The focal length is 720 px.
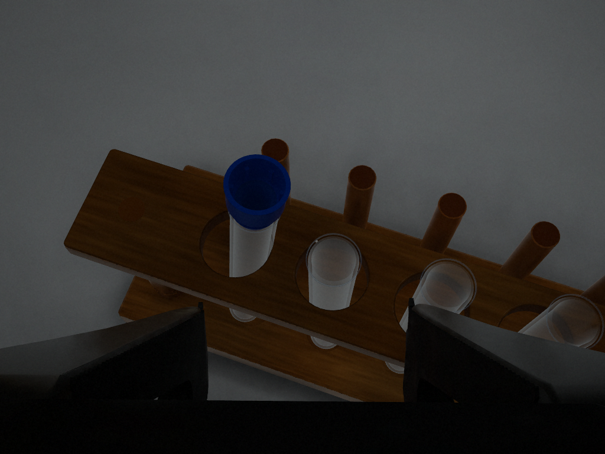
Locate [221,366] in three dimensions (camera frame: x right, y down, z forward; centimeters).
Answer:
(-3.1, 5.4, 28.1)

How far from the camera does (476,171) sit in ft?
1.025

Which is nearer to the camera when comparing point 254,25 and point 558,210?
point 558,210

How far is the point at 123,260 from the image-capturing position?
0.688 ft

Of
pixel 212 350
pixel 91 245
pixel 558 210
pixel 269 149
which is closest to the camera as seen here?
pixel 91 245

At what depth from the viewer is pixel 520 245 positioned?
0.239 meters

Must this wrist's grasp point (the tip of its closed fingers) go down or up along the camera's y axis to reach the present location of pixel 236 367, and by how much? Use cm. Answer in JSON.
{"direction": "down", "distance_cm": 3.4}

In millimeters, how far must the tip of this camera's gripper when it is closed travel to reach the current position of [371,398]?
134

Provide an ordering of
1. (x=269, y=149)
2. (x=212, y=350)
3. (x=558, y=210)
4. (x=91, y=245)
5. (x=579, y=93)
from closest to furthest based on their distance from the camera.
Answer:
(x=91, y=245), (x=269, y=149), (x=212, y=350), (x=558, y=210), (x=579, y=93)

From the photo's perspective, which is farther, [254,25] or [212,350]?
[254,25]

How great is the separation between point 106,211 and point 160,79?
0.428 ft

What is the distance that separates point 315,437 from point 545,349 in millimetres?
41

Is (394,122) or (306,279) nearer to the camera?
(306,279)

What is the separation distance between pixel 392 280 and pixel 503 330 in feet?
0.352

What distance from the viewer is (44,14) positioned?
1.128ft

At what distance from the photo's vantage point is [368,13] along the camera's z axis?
34.4cm

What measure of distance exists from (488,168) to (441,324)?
0.219 metres

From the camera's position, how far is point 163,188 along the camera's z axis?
0.218 m

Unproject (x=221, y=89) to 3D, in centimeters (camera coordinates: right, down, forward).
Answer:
(-3.7, -6.2, 32.8)

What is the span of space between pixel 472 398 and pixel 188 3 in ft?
0.979

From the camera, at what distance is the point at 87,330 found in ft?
0.939

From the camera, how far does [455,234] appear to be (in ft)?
0.988

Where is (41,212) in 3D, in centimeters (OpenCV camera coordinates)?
(-11.0, -0.6, 30.5)

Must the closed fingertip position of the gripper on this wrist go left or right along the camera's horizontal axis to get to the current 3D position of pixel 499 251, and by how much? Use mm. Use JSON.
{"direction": "right", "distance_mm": 81}

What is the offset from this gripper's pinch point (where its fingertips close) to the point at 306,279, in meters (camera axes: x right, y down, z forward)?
(0.001, 0.000, 0.142)

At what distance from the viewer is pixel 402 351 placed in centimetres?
20.0

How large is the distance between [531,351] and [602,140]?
0.262 metres
